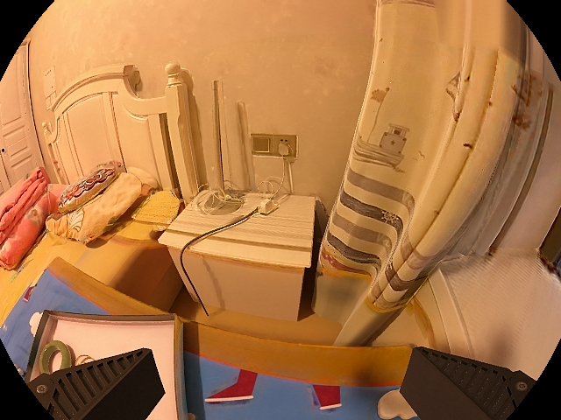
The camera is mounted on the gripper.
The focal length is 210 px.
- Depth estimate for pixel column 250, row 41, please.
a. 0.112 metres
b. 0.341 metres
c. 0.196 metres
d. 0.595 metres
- d
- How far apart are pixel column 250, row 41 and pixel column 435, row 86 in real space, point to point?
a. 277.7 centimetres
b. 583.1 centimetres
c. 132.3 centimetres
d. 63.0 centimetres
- d
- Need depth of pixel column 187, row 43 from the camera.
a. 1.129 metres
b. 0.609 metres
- b
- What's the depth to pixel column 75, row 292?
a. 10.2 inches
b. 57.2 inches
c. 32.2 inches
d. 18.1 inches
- a
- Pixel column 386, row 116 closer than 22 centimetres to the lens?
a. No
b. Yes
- a
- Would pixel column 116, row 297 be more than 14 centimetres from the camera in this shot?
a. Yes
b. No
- a
